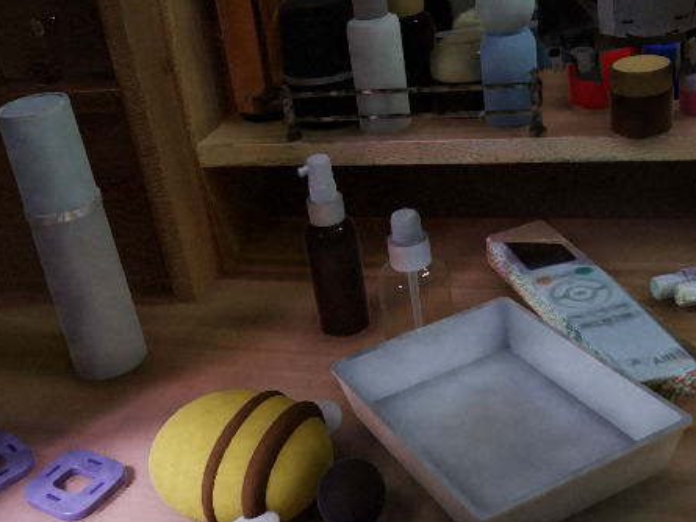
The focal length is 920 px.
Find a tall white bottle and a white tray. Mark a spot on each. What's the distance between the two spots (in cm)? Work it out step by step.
Tall white bottle: pixel (72, 246), depth ≈ 53.5 cm
White tray: pixel (455, 402), depth ≈ 49.9 cm
Offset across the image ≈ 23.4 cm
Depth offset = 53.5 - 49.9 = 3.6 cm
Distance = sqrt(offset across the image^2 + depth offset^2) = sqrt(23.4^2 + 3.6^2) = 23.7 cm
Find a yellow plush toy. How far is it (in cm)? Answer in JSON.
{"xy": [241, 471], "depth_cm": 41.3}
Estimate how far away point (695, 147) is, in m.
0.528
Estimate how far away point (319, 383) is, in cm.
54.0
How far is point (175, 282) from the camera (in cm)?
64.9
